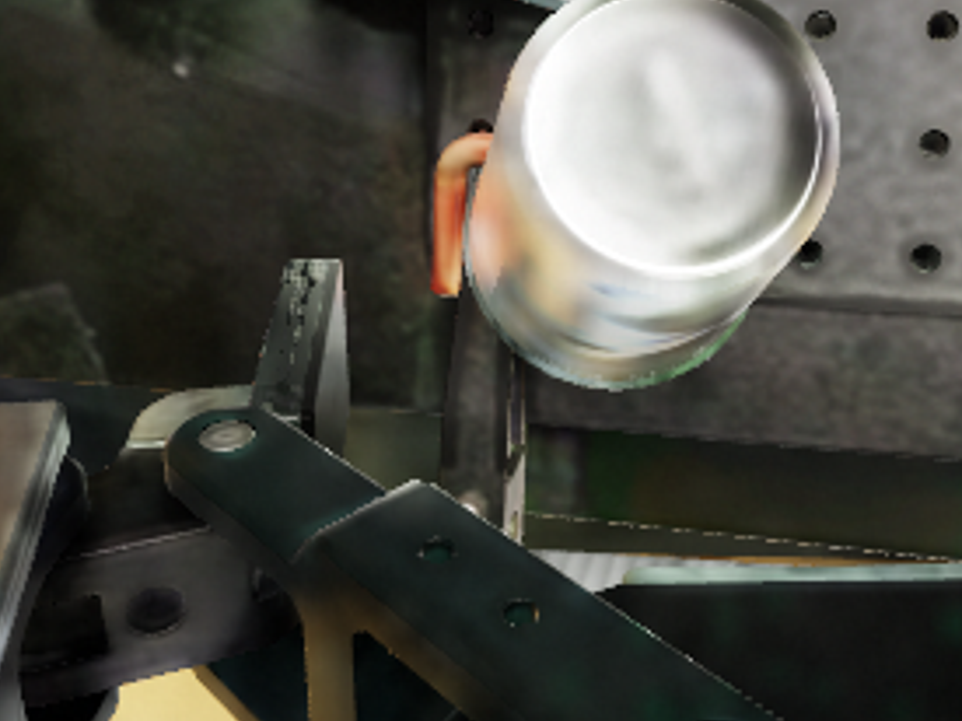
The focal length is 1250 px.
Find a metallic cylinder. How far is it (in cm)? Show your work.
Position in the image: (652, 187)
Edge pixels: (507, 89), (779, 271)
Span in pixels = √((779 − 507)² + (271 − 89)²) = 327 px
Real span ≈ 4.9 cm
Distance = focal length × real span / span in pixels = 1250 × 4.9 / 327 = 18.7 cm
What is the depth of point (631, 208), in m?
0.185
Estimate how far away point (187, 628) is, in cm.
11.5
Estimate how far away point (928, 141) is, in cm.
28.5
